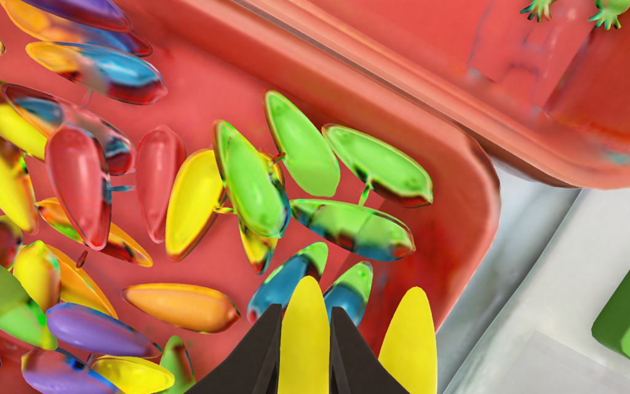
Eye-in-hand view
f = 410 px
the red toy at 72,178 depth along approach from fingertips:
60 mm
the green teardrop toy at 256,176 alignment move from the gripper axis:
21 mm left, 19 mm up
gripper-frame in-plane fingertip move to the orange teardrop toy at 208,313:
44 mm left, 41 mm down
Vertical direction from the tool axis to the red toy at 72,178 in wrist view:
up
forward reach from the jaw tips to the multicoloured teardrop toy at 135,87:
84 mm
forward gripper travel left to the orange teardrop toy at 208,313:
49 mm
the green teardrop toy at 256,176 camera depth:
157 mm
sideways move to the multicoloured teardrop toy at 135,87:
74 mm left
